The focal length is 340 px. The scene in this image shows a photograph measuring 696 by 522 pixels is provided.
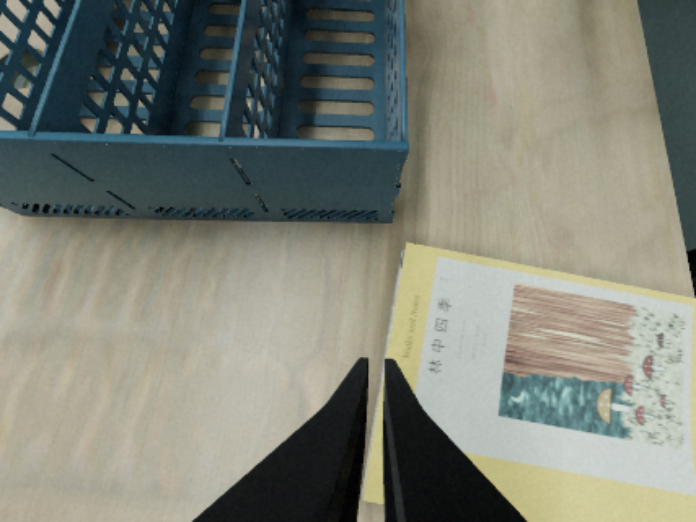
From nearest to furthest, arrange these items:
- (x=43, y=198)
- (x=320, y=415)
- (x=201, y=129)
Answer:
(x=320, y=415) → (x=43, y=198) → (x=201, y=129)

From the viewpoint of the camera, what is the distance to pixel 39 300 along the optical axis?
232mm

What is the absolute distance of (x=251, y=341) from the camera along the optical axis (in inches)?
8.73

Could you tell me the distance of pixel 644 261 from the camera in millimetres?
230

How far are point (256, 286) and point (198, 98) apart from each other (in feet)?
0.525

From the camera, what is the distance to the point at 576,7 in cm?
30.0

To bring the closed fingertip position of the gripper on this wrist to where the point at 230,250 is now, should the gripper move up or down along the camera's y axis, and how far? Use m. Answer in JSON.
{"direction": "up", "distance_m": 0.044}

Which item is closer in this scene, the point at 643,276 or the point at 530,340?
the point at 530,340

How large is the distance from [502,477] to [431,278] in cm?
11.5

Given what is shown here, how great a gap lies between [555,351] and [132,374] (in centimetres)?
25.4

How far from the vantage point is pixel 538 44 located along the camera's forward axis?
0.288 metres

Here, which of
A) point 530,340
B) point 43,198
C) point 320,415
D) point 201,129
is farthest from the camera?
point 201,129

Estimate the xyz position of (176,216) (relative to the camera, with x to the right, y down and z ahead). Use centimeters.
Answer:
(-11.4, -3.0, 23.9)

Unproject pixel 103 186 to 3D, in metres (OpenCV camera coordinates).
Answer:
(-0.136, -0.041, 0.202)

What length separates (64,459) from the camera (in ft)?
0.675

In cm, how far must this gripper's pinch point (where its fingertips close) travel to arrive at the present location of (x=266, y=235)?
15.5

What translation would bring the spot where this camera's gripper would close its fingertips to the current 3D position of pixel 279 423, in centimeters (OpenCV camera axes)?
(-5.0, 6.0, 9.6)

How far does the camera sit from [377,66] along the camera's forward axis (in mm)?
279

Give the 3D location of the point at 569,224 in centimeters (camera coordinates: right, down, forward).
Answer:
(16.3, -2.7, 24.0)

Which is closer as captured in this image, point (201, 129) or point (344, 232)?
point (344, 232)

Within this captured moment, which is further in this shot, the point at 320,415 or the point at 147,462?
the point at 147,462

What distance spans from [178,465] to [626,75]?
44.0 centimetres

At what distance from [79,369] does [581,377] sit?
11.82 inches

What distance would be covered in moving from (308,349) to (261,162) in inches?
4.59

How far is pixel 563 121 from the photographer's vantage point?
0.265 m

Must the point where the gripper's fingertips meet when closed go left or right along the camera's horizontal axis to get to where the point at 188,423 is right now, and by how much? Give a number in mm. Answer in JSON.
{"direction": "left", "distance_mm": 103}

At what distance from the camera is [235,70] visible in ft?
0.558
